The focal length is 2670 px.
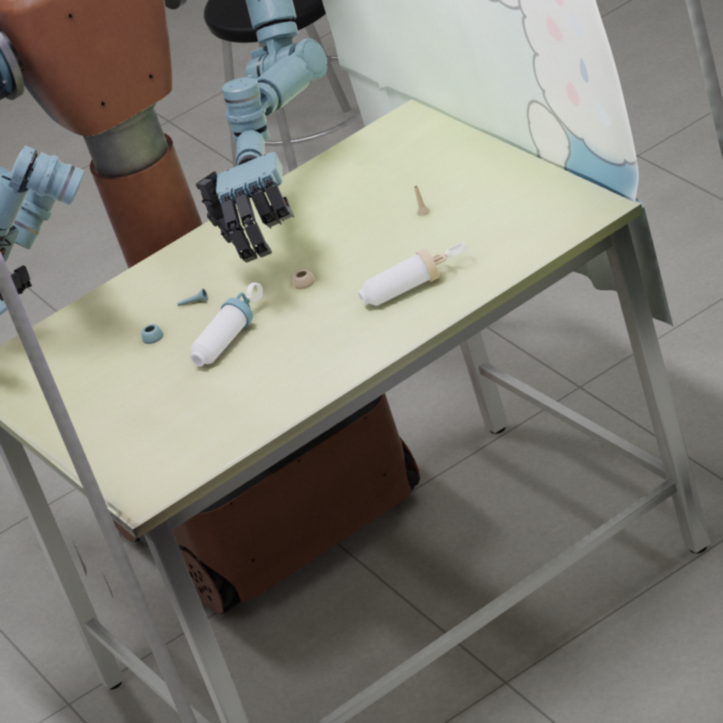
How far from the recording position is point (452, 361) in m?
5.532

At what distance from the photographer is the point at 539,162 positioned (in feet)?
15.159

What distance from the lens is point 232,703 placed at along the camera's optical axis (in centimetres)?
432.2

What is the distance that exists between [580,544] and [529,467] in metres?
0.520

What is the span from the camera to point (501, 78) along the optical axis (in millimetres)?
4615

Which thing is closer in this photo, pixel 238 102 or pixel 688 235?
pixel 238 102

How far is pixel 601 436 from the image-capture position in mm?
4901

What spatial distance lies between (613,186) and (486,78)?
345mm

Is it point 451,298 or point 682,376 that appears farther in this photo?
point 682,376

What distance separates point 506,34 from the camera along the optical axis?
177.70 inches

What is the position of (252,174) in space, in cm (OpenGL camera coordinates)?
(-18.0, 30.8, -441.2)

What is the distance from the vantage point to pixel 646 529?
4.921m

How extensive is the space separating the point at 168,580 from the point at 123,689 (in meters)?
0.852

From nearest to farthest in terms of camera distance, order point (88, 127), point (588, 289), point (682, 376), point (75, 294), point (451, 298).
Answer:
1. point (451, 298)
2. point (88, 127)
3. point (682, 376)
4. point (588, 289)
5. point (75, 294)

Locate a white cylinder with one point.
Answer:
[215, 337]

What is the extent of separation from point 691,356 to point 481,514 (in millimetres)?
571

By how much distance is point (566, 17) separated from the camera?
4.321 m

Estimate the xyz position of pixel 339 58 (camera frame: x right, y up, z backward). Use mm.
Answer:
(-41, 575, -5086)
